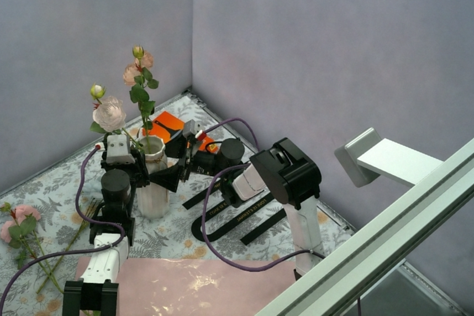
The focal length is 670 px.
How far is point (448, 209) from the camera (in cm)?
51.6
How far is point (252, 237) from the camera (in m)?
1.69
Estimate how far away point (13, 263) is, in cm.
161.6
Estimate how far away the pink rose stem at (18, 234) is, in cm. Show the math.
Physical size ≈ 8.5 cm
Endpoints: (1, 236), (35, 233)
Apparent size = √((35 − 1)² + (236 − 233)²) = 34 px
Depth = focal length × physical size / apparent size = 670 × 8.5 / 34 = 167.5 cm
